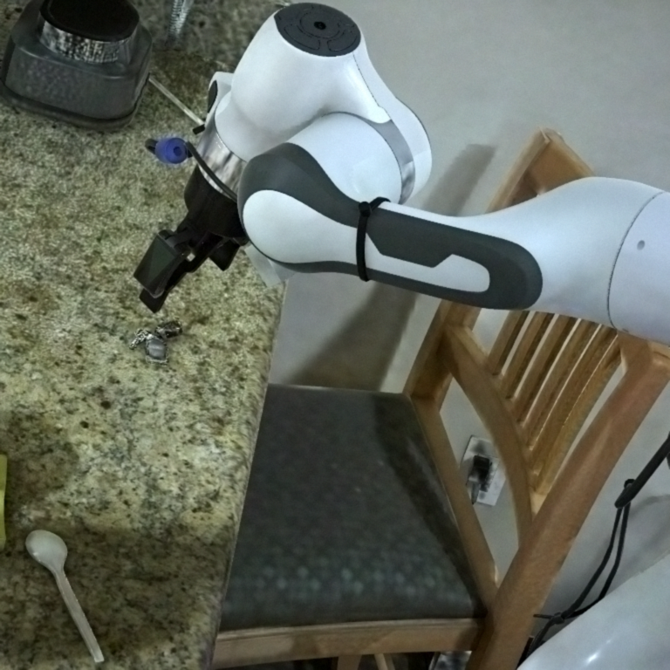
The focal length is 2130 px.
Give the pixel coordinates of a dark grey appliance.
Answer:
(108, 69)

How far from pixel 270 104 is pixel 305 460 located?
104.5cm

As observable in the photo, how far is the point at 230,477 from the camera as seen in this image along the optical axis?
212.9 cm

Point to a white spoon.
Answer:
[48,543]

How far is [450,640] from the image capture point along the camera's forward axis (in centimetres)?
261.3

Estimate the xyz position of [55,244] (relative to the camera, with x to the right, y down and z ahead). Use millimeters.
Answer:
(-310, -100, 2359)

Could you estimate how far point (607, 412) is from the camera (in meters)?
2.41

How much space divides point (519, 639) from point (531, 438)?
0.832ft

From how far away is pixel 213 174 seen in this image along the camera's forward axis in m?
1.71

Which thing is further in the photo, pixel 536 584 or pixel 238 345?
pixel 536 584

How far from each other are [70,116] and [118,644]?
2.760ft

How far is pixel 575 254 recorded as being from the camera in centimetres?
156.8

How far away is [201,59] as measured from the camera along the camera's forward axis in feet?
9.04

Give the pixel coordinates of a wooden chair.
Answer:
[355, 563]

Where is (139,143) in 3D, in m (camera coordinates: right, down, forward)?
(-0.236, -0.231, 2.563)

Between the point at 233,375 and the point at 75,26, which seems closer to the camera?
the point at 233,375

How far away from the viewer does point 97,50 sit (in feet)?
8.25

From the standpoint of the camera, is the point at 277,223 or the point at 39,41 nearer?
the point at 277,223

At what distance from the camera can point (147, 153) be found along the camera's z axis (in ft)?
8.37

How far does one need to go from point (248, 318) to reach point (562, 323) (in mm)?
473
